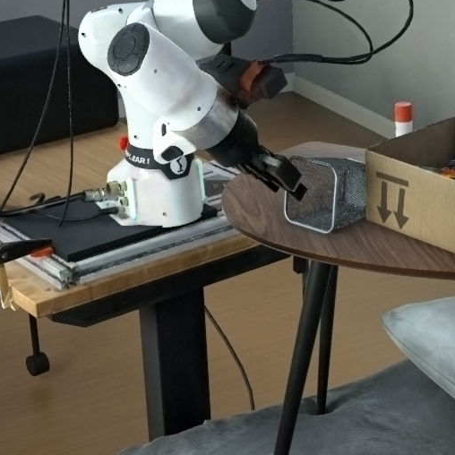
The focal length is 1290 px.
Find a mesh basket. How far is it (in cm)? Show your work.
Position in the image: (357, 184)
Edge pixels: (323, 233), (328, 157)
Size in pixels = √((328 − 323)² + (233 − 157)²) = 76 px
Actual size ≈ 11.3 cm
Distance from the camera = focal length × actual size / size in pixels = 1290 × 11.3 / 76 = 191.8 cm
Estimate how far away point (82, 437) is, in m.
3.150
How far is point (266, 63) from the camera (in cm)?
170.2
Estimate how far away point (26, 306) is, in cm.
215.0
